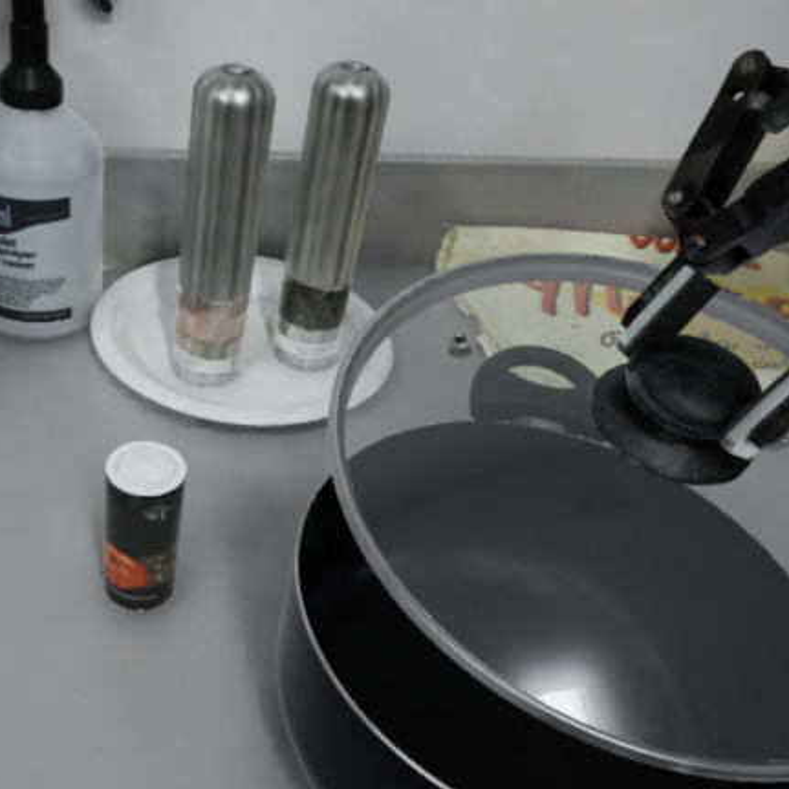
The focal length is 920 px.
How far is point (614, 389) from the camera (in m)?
0.34
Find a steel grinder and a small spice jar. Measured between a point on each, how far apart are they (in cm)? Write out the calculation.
Steel grinder: at (317, 321), depth ≈ 67.0 cm
Small spice jar: at (147, 537), depth ≈ 46.9 cm
Gap in the image plane ≈ 16.8 cm
Depth gap = 67.0 − 46.9 = 20.1 cm
Distance = √(gap in the image plane² + depth gap²) = √(16.8² + 20.1²) = 26.2 cm
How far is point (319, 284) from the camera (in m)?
0.65
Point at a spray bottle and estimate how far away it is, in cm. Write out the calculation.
Location: (50, 207)
Edge pixels: (32, 112), (32, 338)
Span in the image = 338 − 112 = 226 px
True span ≈ 16.1 cm
Distance from the camera = focal length × true span / span in the image = 920 × 16.1 / 226 = 65.5 cm
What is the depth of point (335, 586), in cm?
52.3
